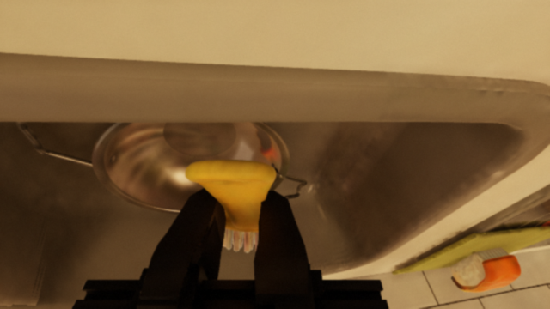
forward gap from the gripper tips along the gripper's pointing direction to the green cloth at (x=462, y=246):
21 mm
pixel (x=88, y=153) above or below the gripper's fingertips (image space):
above
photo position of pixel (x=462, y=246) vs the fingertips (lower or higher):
lower
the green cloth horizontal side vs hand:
right
